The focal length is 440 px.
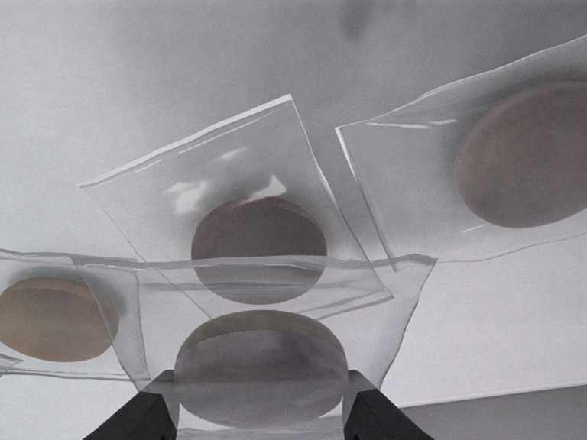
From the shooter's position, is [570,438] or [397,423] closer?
[397,423]

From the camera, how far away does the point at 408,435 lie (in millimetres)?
76

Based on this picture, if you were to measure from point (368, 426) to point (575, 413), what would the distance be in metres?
0.21

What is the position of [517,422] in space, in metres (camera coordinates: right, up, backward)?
(0.120, -0.108, -0.236)

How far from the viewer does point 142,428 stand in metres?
0.08

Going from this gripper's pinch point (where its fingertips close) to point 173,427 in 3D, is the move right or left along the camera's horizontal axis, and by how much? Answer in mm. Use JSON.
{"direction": "left", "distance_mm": 21}

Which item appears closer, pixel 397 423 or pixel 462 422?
pixel 397 423

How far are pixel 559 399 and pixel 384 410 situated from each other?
208 millimetres

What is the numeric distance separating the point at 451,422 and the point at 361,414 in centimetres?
18.3

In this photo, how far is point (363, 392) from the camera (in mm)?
94

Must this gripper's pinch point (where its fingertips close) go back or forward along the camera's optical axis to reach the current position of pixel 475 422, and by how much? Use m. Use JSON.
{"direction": "forward", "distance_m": 0.130}

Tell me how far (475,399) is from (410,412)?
0.122 ft

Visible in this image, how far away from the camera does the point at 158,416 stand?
0.09 meters

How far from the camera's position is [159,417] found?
0.09m

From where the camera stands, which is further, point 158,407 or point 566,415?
point 566,415

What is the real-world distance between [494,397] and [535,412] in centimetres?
2.0

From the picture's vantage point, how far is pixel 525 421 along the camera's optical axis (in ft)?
0.77

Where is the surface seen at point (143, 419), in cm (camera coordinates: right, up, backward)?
(-2.7, -3.6, -8.0)

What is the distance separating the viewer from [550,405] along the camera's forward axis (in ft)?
0.78

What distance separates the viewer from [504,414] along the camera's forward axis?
240mm

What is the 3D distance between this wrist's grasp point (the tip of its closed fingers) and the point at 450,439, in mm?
174

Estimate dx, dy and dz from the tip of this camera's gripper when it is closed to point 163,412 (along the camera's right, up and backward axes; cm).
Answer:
(-2.0, 0.2, 1.8)

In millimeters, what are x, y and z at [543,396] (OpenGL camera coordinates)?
(137, -97, -242)

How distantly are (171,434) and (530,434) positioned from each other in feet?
0.69

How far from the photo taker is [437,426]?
24.4 centimetres
